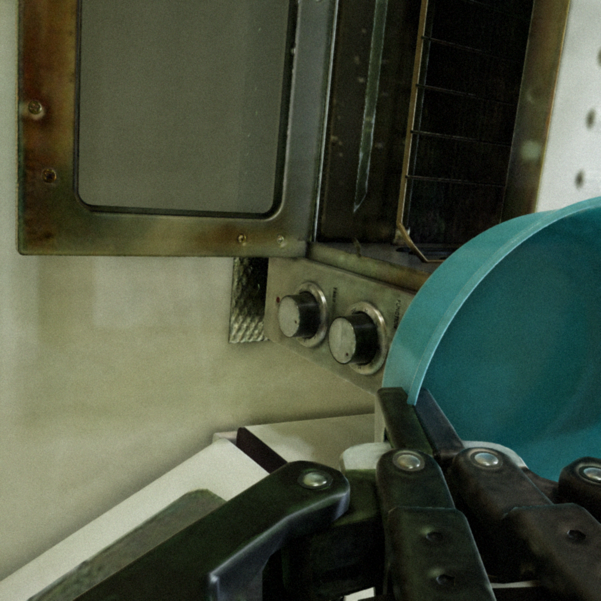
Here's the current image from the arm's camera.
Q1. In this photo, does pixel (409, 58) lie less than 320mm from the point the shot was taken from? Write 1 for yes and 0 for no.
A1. 0

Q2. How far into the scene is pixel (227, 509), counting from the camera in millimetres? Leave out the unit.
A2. 105

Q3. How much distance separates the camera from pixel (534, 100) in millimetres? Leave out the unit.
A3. 302

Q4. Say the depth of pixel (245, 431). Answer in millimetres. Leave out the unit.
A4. 515

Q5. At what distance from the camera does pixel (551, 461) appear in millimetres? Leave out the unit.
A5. 223

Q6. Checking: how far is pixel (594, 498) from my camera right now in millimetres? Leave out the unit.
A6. 112

